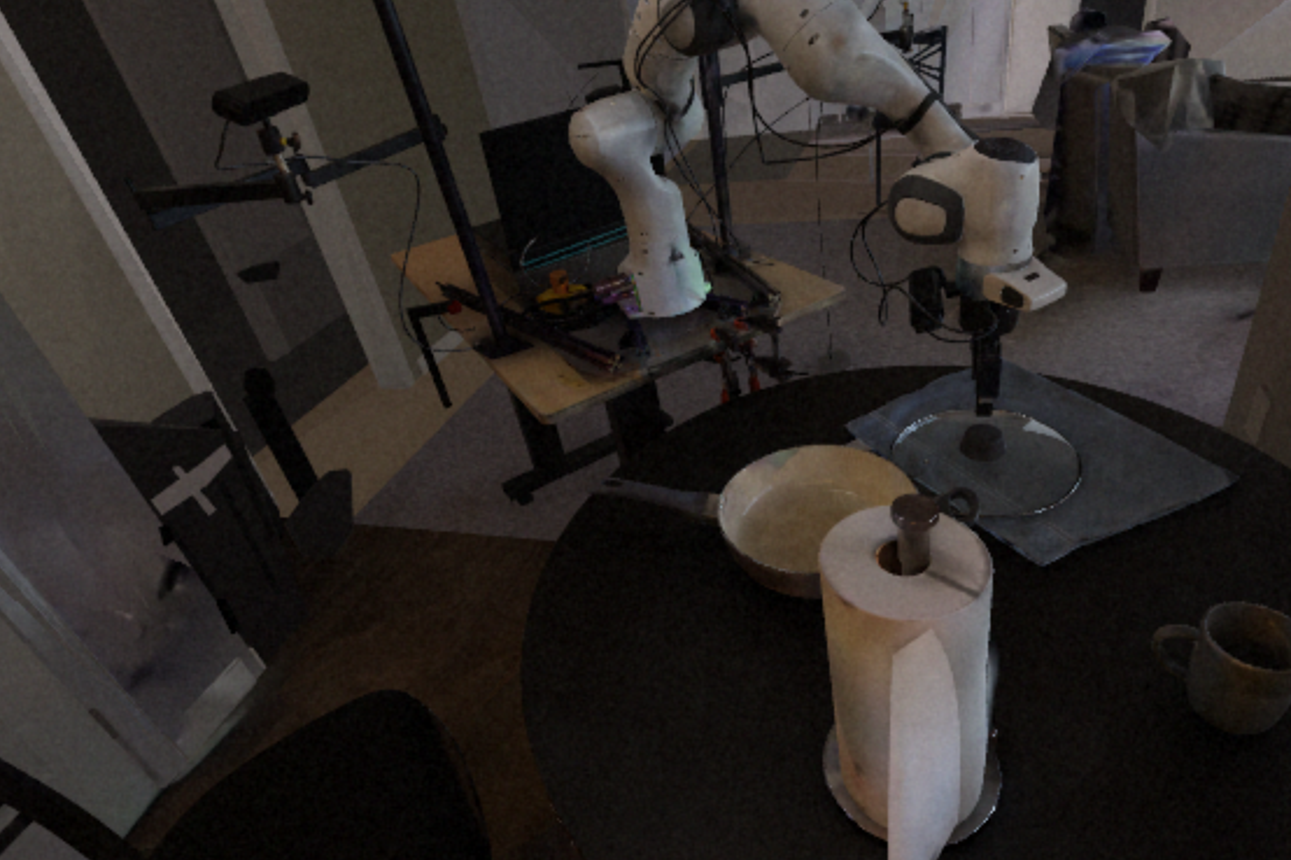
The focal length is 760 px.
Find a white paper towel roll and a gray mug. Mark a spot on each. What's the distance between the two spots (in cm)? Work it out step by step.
White paper towel roll: pixel (886, 644), depth ≈ 55.1 cm
Gray mug: pixel (1259, 660), depth ≈ 75.5 cm
Gap across the image ≈ 42.4 cm
Depth gap = 75.5 - 55.1 = 20.4 cm
Distance = √(gap across the image² + depth gap²) = √(42.4² + 20.4²) = 47.1 cm
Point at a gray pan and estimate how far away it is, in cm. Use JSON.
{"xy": [760, 527], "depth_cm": 107.5}
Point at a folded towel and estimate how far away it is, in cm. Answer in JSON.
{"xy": [1147, 485], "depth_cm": 103.4}
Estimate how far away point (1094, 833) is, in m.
0.680
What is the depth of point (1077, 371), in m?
2.668
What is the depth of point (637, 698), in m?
0.867
